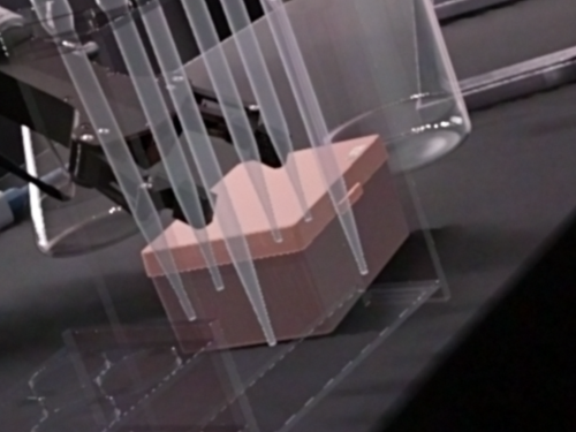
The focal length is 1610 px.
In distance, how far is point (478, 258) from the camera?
29.69 inches

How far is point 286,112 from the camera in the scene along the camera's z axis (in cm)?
116.3

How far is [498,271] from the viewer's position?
73.1 cm

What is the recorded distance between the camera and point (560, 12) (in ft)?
3.838

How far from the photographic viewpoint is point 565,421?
2.414ft

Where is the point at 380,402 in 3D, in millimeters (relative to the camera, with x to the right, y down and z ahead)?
(36, 74, 640)

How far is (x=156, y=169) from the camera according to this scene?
113.1cm

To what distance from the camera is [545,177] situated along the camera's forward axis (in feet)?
2.728

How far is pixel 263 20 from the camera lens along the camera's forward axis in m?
1.563

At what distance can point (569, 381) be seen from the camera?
74.3 centimetres
